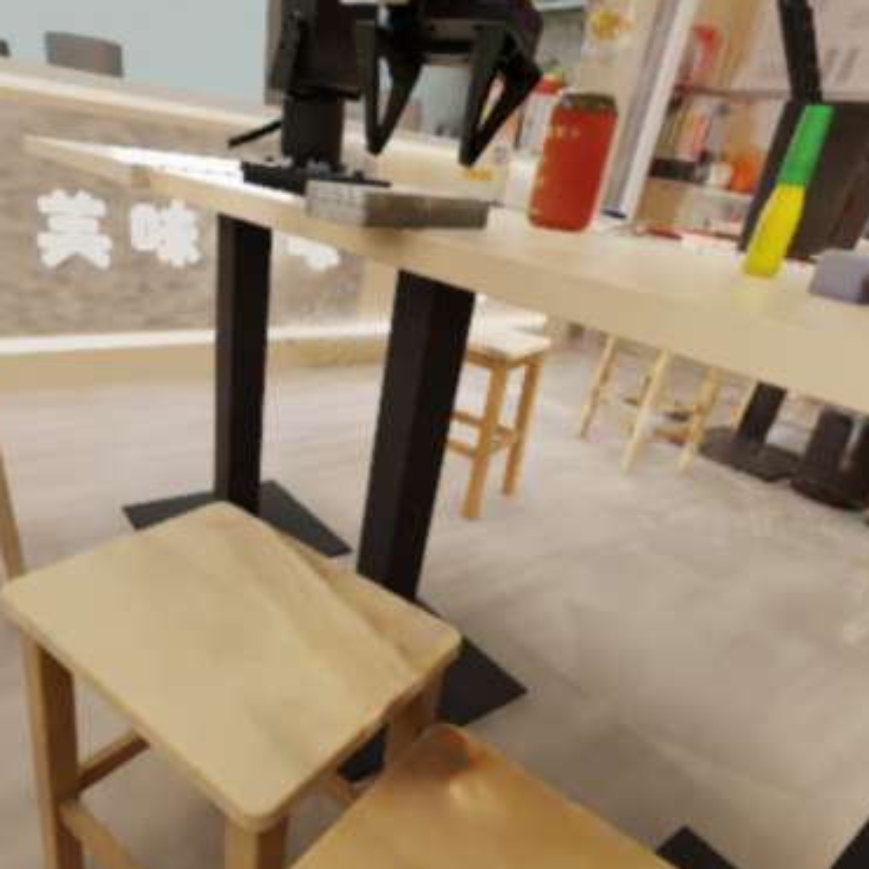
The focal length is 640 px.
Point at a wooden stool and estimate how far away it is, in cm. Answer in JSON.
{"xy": [500, 340], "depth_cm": 156.0}
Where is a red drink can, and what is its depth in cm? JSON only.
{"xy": [591, 125], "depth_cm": 58.2}
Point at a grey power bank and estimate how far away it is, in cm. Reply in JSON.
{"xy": [415, 207], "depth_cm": 44.0}
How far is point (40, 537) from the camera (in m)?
1.38
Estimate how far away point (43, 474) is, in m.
1.62
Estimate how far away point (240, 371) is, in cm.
126.4
